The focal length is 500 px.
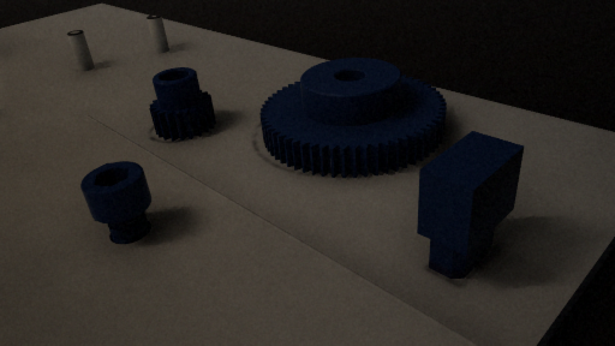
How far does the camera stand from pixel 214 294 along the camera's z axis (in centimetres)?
9.5

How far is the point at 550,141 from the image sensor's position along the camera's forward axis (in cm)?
15.9

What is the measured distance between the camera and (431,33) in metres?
0.280

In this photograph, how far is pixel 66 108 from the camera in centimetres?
21.5

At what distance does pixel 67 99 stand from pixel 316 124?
12.8cm

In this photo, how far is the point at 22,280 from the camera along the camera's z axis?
10.3 centimetres

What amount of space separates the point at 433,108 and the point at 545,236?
0.188 ft

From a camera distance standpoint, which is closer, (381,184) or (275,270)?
(275,270)

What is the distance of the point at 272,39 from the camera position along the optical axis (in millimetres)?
296

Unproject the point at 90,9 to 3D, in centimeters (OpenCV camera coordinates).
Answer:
(-16.2, -12.3, 37.6)

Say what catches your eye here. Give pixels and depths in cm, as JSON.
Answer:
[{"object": "small blue gear", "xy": [180, 90], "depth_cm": 17.4}, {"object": "small blue bolt", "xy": [107, 203], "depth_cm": 10.3}, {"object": "large blue gear", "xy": [378, 101], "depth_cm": 15.4}]

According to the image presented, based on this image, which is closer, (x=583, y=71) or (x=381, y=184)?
(x=381, y=184)

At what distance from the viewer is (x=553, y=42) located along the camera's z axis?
0.825 feet

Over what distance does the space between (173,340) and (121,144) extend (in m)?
0.082

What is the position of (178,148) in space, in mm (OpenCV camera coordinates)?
(-45, -9, 176)

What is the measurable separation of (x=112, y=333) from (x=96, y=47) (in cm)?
24.0

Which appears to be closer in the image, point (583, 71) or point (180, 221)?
point (180, 221)

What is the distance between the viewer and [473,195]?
0.095m
